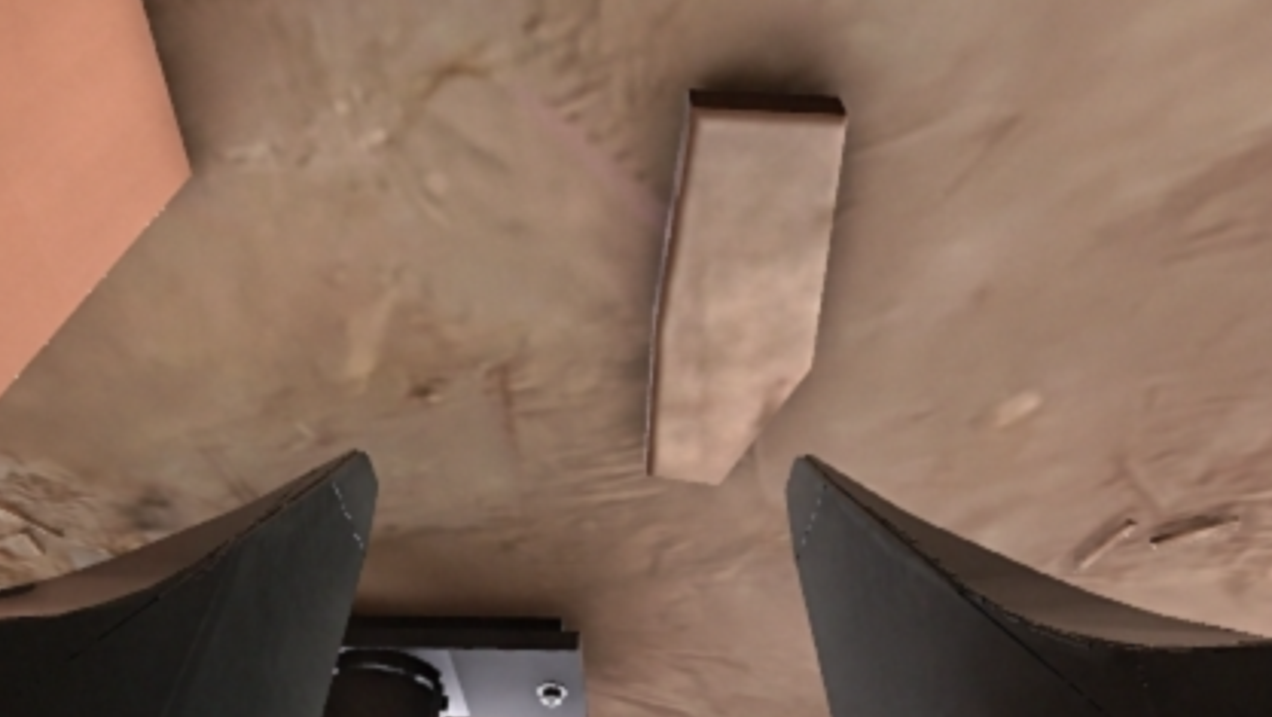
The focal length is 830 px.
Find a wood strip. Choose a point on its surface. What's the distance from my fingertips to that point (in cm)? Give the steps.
Where the fingertips would meet: pixel (576, 445), depth ≈ 14.6 cm
Wood strip: pixel (758, 321), depth ≈ 27.5 cm
Ahead = object depth - fingertip depth = 27.5 - 14.6 = 12.9 cm
Right of the fingertips ≈ 6.2 cm
Down from the fingertips ≈ -2.6 cm
Total distance = √(ahead² + right² + down²) = √(12.9² + 6.2² + (-2.6)²) = 14.5 cm
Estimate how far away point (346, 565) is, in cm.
13.8
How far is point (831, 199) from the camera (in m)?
0.245
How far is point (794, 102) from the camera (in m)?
0.234
